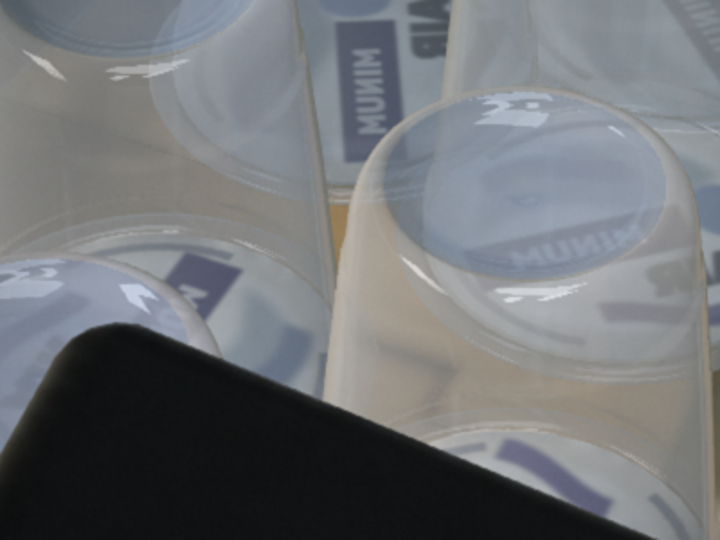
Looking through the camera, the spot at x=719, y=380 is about 56 centimeters away.
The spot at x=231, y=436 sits 19 centimeters from the camera.
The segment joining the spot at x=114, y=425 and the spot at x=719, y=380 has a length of 39 centimeters.
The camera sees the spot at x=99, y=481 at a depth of 18 centimeters.
